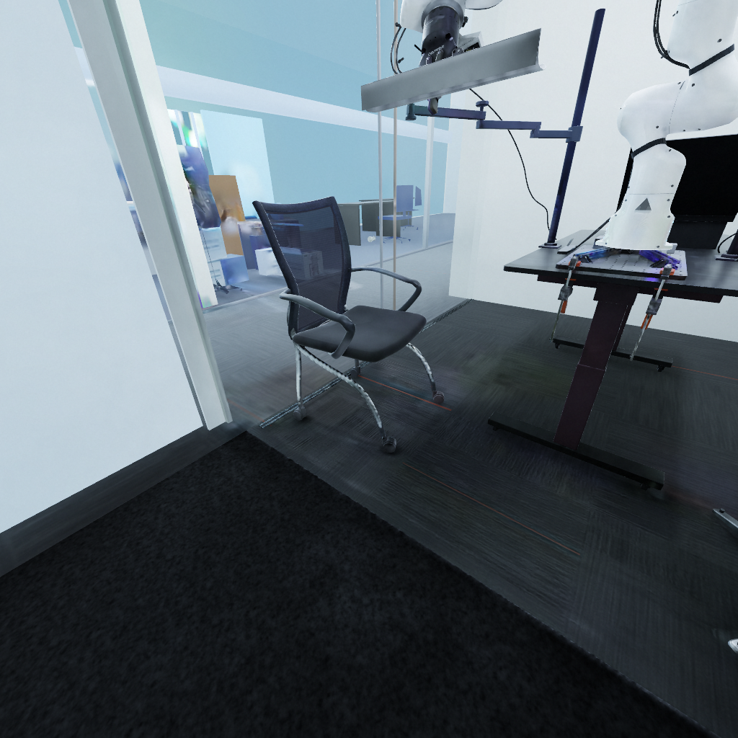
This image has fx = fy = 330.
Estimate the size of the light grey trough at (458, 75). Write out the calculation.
True size ≈ 30.0 cm
Edges: (361, 106), (538, 50)
Size in pixels = √((538 − 361)² + (106 − 50)²) = 186 px
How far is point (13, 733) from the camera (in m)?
0.659
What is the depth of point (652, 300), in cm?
84.0
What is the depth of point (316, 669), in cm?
73.2
